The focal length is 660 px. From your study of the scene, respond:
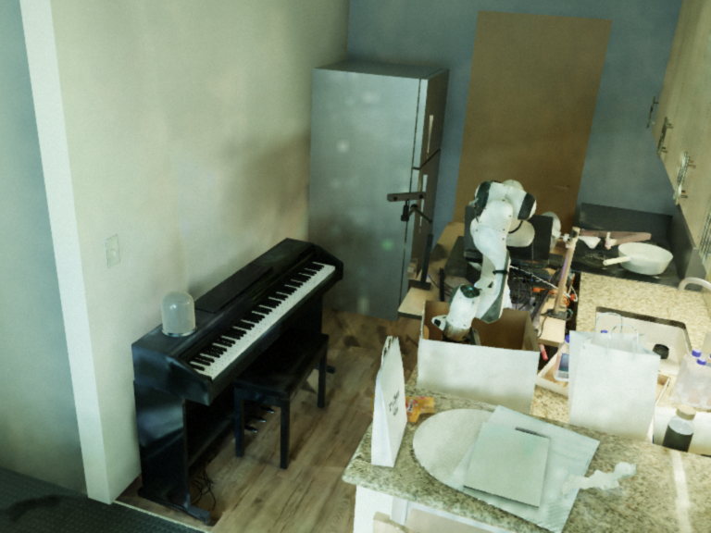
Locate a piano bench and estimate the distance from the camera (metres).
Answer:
(296, 350), 3.332 metres

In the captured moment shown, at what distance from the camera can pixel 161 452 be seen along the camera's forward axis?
281.1cm

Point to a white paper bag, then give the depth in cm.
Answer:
(626, 404), 200.1 cm

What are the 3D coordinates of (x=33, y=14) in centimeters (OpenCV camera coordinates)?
(-103.9, -81.5, 212.7)

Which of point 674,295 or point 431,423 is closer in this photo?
point 431,423

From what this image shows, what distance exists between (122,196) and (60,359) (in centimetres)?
72.1

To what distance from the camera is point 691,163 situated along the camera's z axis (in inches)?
102.02

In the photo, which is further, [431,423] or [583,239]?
[583,239]

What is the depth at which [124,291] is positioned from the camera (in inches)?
107.72

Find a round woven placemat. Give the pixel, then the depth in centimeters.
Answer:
(445, 452), 188.1 centimeters

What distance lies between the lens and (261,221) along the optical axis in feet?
12.774

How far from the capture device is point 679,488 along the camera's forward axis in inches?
70.98

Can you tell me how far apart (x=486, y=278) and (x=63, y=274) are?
65.76 inches

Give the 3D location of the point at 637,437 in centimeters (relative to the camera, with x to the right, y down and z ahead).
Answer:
(87.3, 52.9, 203.8)

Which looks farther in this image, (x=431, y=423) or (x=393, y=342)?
(x=431, y=423)

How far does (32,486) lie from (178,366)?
1068 mm

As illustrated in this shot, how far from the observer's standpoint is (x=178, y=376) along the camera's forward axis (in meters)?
2.592

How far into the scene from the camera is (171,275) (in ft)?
10.042

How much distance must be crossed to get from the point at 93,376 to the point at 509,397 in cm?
163.5

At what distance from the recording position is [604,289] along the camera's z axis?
3281mm
